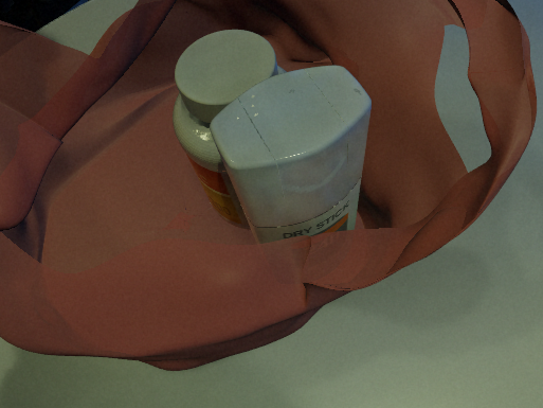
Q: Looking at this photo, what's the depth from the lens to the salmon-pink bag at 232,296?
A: 15.5 cm.
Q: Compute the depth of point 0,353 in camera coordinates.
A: 22.3 cm.
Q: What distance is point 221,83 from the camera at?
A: 15.9 cm.
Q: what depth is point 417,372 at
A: 19.9 cm.
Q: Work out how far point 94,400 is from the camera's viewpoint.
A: 20.9 cm.
